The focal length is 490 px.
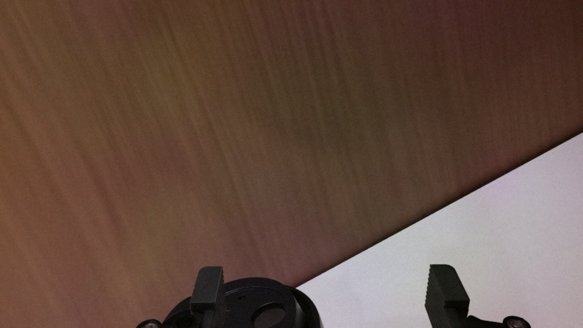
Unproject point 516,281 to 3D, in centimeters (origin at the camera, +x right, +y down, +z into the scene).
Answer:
(16.6, 8.7, 36.3)

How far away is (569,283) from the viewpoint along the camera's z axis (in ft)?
1.135

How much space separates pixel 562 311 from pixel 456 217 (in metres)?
0.146

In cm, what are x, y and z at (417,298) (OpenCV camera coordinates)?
(9.6, 10.3, 37.6)

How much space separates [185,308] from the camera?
0.255m

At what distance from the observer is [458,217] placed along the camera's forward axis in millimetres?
459

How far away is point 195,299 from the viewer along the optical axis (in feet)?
0.499

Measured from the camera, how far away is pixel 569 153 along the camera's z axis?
1.673ft

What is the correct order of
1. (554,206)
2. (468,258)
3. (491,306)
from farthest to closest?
1. (554,206)
2. (468,258)
3. (491,306)

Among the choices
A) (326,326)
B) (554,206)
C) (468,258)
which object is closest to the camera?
(326,326)

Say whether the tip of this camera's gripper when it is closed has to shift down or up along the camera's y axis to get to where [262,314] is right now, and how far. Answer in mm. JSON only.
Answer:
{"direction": "down", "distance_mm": 45}

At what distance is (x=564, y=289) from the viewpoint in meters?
0.343

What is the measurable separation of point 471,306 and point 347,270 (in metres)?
0.113

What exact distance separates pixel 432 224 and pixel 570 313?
0.154 meters

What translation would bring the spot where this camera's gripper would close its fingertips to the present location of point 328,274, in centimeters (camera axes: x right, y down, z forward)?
(2.1, 5.5, 26.6)

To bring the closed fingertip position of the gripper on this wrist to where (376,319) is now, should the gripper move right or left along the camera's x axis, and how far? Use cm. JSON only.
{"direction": "right", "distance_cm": 5.2}

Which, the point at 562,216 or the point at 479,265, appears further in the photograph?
the point at 562,216

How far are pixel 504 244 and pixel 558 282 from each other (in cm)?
6.0

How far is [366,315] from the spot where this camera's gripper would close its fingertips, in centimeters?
22.2

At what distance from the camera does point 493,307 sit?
346 mm

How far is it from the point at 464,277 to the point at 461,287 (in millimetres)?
247

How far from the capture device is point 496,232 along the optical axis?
0.423 m

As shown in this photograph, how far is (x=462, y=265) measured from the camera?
39.6 centimetres

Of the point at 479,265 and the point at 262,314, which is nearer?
the point at 262,314

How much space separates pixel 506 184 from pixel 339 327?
0.237m

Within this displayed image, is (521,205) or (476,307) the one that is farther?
(521,205)

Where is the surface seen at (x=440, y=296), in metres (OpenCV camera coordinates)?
(0.047, 0.042, 0.154)
